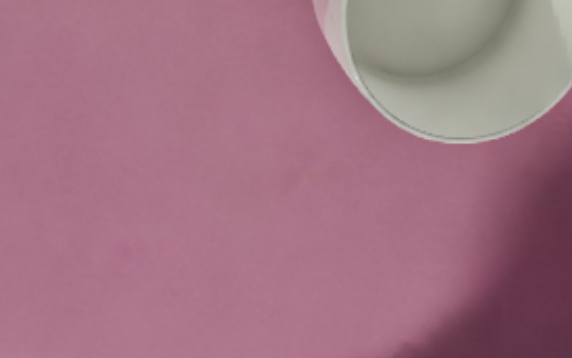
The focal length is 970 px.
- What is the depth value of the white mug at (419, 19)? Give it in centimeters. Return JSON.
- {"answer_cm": 38.9}
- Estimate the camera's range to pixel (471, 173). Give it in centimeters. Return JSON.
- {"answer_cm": 42.2}
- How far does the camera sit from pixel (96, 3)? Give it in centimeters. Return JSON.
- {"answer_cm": 39.6}
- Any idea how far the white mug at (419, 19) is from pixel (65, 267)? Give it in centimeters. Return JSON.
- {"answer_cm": 18.3}
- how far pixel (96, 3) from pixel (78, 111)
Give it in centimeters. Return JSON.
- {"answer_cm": 4.5}
